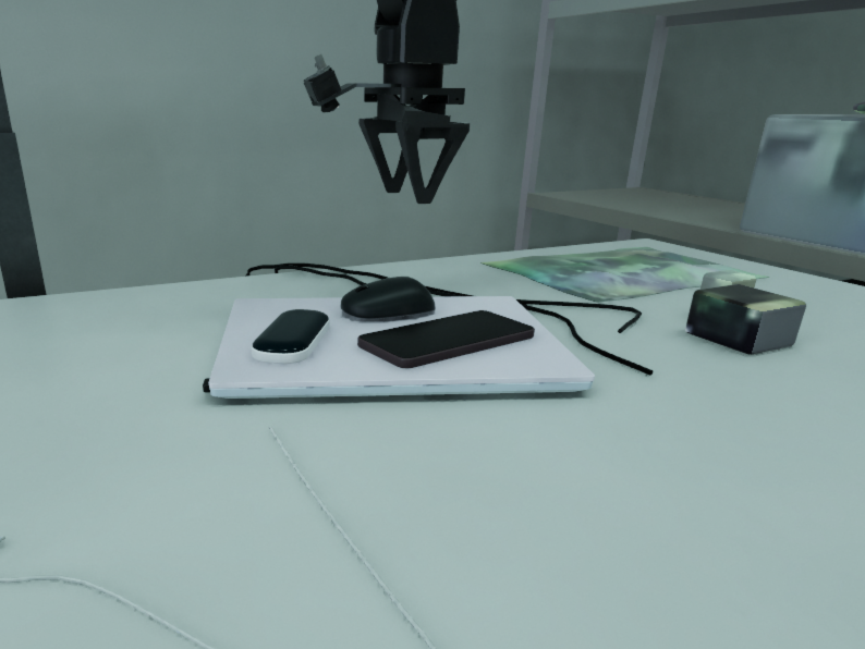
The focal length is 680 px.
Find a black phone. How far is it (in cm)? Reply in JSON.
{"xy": [415, 338], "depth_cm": 60.0}
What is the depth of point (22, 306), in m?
0.775
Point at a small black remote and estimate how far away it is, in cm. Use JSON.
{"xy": [305, 333], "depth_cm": 59.0}
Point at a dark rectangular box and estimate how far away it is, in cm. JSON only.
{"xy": [776, 325], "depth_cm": 64.9}
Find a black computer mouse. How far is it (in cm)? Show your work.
Position in the image: (384, 294)
Edge pixels: (341, 303), (430, 292)
Span in the image = sqrt((430 - 341)**2 + (303 - 292)**2) = 90 px
True span ~ 9.1 cm
Distance = focal length * true span / span in the image = 680 * 9.1 / 90 = 68.8 cm
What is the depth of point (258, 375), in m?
0.542
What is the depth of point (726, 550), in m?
0.371
